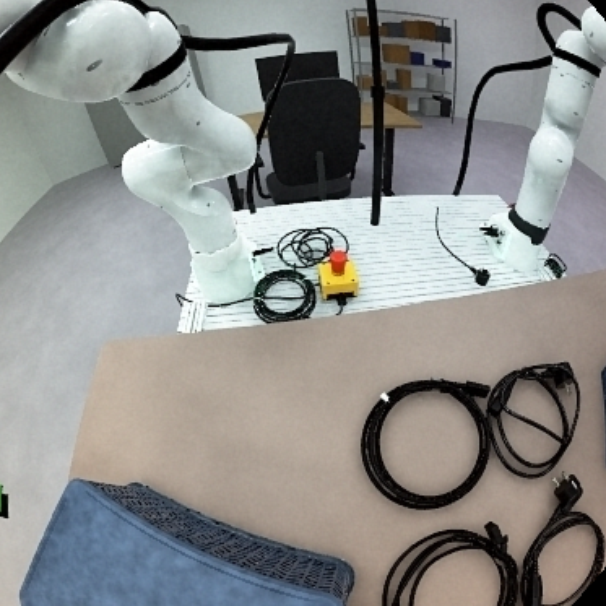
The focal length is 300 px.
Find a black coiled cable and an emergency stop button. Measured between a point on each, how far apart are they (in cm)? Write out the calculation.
Black coiled cable: pixel (494, 538), depth ≈ 17.3 cm
Emergency stop button: pixel (343, 273), depth ≈ 63.0 cm
Offset across the image ≈ 30.8 cm
Depth offset = 63.0 − 17.3 = 45.7 cm
Straight-line distance = √(offset across the image² + depth offset²) = √(30.8² + 45.7²) = 55.1 cm
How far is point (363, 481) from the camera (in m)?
0.293
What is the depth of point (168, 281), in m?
2.020
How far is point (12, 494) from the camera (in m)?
1.029
